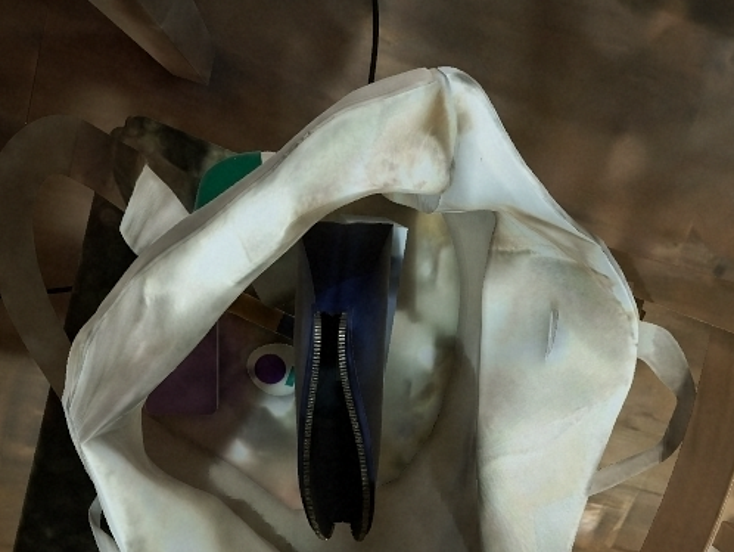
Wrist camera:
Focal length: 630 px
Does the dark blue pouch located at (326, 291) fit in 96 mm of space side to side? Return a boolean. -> True
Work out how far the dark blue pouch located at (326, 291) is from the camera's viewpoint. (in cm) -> 31.2 cm.
